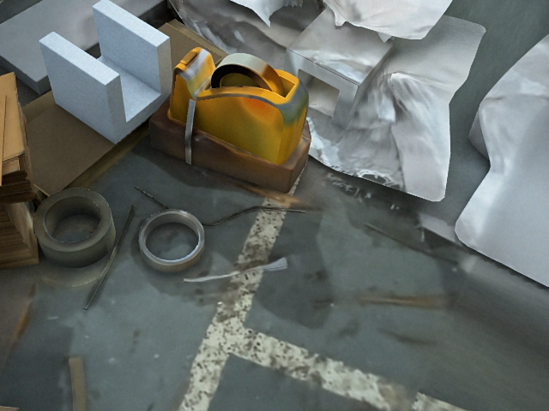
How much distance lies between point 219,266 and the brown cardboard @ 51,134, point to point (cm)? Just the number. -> 32.3
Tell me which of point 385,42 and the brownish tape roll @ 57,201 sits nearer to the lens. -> brownish tape roll @ 57,201
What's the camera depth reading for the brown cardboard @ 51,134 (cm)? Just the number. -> 89.2
